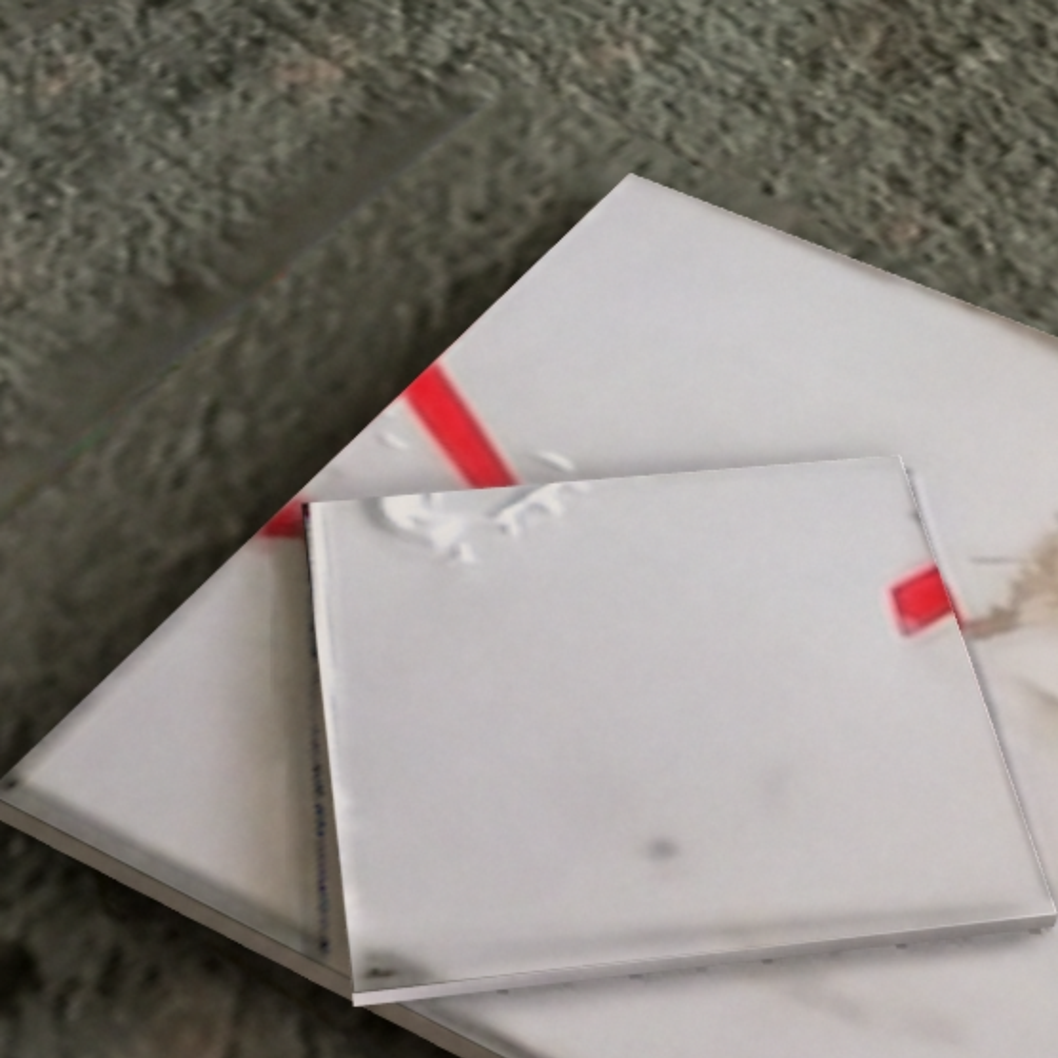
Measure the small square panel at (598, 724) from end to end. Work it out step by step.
True size ~ 9.2 cm
Edges: (327, 755), (978, 682)
Size in pixels = sqrt((978 - 327)**2 + (755 - 682)**2) = 655 px
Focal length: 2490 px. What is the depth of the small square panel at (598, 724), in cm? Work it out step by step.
Depth = focal length * true size / size in pixels = 2490 * 9.2 / 655 = 35.0 cm
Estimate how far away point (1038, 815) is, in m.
0.343
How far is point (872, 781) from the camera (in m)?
0.341
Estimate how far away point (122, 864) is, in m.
0.328
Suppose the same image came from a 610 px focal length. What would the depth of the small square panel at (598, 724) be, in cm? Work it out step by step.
Depth = focal length * true size / size in pixels = 610 * 9.2 / 655 = 8.6 cm
